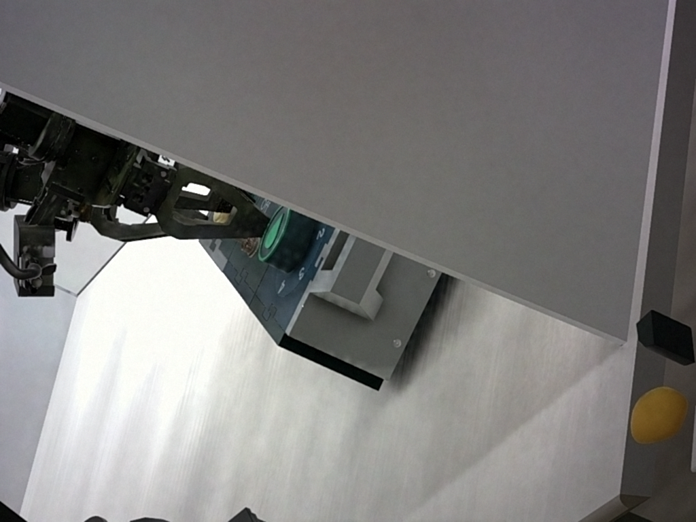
How much farther from the viewer is the spot at (101, 456) than the spot at (656, 205) in m? Reply in plain English.
I'd say 0.8 m.
Is the spot at (67, 474) or the spot at (217, 198) the nearer one? Reply in plain English.
Closer: the spot at (217, 198)
i need the depth for the spot at (433, 467)
Report lengths in m. Reply in plain English.
About 1.5 m from the camera.
